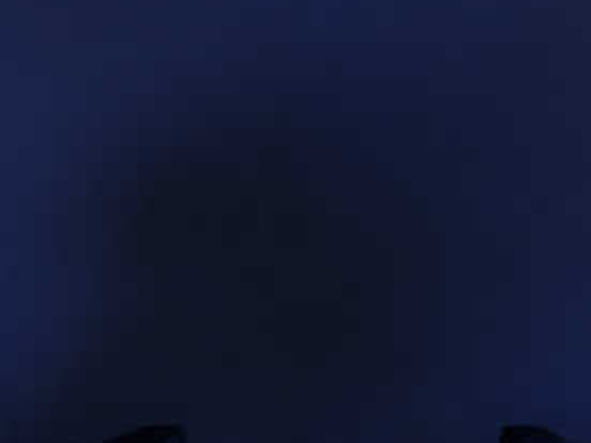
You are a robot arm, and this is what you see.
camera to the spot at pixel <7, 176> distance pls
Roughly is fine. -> Close to 0.16 m.
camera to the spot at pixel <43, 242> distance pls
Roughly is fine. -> Close to 0.15 m.
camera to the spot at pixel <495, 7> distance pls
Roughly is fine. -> Close to 0.16 m.
